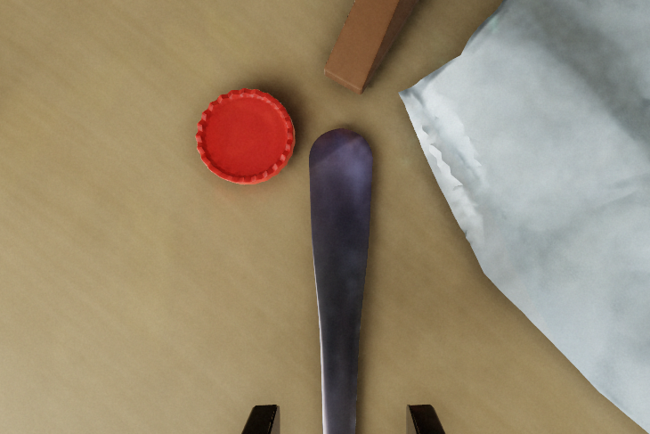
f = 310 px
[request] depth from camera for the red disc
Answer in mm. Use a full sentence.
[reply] In camera coordinates, the red disc has a depth of 104 millimetres.
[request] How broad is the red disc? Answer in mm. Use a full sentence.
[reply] Edge to edge, the red disc spans 33 millimetres.
